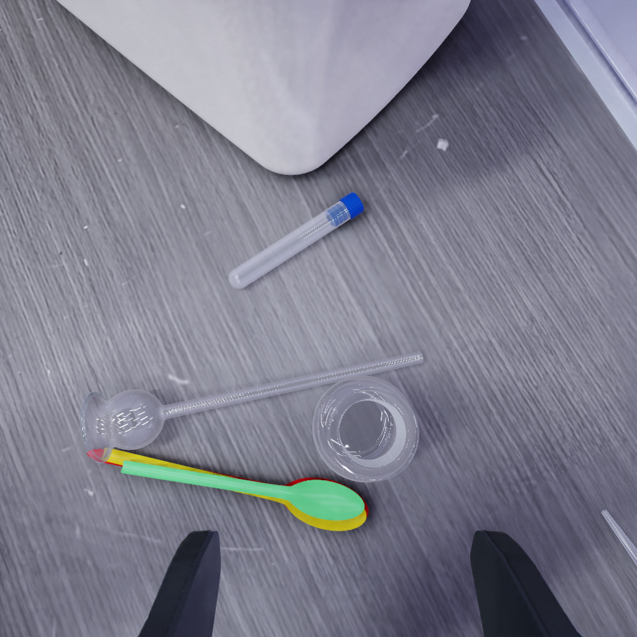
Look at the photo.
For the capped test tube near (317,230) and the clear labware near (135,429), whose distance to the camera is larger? capped test tube
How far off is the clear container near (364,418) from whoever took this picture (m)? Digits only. 0.22
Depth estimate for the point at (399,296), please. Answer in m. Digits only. 0.24
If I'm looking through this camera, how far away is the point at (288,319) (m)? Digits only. 0.24
